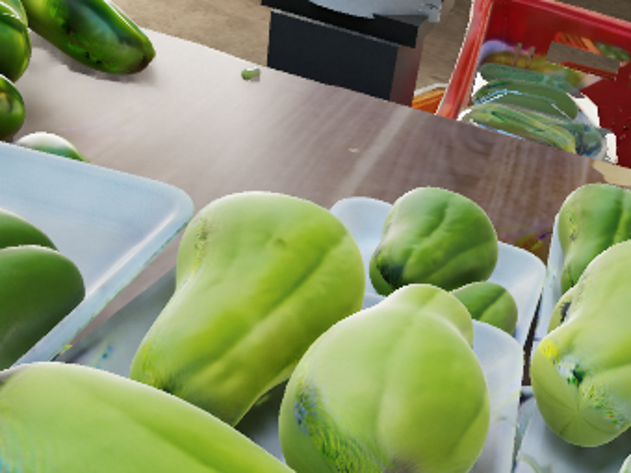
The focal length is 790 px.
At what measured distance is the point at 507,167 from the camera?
0.629 metres

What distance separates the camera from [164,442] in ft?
0.575

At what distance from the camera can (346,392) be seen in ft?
0.672

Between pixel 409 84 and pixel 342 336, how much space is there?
2.529 ft

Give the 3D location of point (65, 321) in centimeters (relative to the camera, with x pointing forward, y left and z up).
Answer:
(25.9, 7.5, -2.7)

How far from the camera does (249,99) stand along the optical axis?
671 mm

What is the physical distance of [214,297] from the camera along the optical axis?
248mm

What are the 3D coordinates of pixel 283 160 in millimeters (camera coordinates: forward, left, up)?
(587, 20, 53)

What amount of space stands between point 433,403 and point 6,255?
5.19 inches

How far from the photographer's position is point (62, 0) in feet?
2.119

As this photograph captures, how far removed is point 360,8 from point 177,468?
29.12 inches

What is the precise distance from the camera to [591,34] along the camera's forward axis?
112.6 cm

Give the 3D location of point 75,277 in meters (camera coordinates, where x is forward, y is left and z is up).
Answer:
(0.269, 0.074, -0.014)

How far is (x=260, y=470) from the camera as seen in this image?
0.178 m

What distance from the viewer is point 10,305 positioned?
24.1 centimetres
